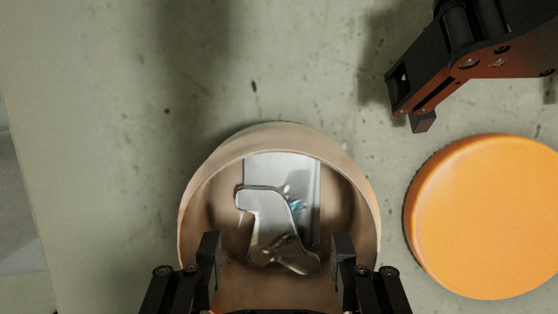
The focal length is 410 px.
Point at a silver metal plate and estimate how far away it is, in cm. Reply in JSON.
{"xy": [293, 209], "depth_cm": 22.0}
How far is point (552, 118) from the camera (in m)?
0.217
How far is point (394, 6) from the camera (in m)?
0.207
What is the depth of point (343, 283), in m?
0.151
